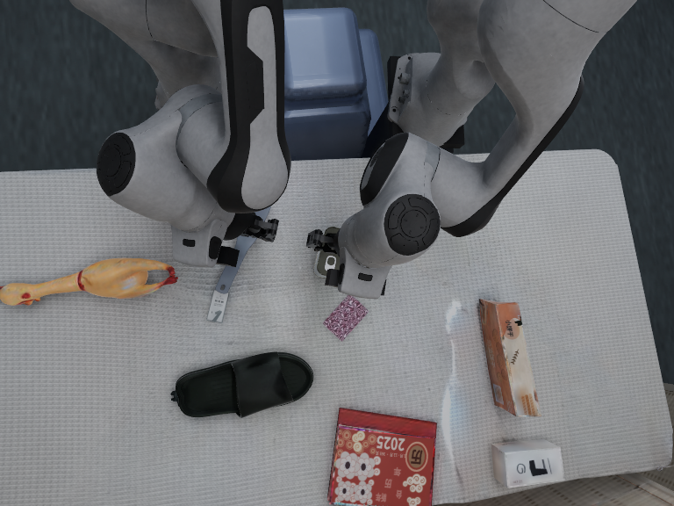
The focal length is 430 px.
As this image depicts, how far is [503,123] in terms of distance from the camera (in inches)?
73.16

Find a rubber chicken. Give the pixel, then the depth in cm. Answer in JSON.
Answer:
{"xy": [103, 285], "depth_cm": 79.8}

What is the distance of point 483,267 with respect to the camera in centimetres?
99.1

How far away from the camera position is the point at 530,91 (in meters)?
0.414

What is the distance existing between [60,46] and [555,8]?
1843 mm

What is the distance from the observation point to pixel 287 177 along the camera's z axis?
499 millimetres

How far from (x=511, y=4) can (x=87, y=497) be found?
102.5 centimetres

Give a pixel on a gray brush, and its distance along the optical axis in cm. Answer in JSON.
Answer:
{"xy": [246, 243], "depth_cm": 88.1}

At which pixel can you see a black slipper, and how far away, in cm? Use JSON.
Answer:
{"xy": [241, 395], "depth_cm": 79.9}

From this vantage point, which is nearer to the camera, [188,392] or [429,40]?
[188,392]

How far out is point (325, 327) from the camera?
3.020 feet

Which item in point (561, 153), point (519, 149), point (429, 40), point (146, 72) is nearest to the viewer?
point (519, 149)

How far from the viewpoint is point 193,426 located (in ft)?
2.819

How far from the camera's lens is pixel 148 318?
2.850ft

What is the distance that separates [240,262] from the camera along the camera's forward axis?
2.857 feet

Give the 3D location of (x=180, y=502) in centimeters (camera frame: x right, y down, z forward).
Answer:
(-30.7, 48.9, 84.1)

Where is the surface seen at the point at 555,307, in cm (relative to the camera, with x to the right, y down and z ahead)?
(51.1, 12.9, 100.7)

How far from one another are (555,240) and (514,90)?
0.713 metres

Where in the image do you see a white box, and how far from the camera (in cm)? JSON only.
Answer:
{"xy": [526, 465], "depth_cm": 89.6}

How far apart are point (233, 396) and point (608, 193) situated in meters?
1.000

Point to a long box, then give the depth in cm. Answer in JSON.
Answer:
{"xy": [500, 325], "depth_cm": 89.1}

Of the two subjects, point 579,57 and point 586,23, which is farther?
point 579,57
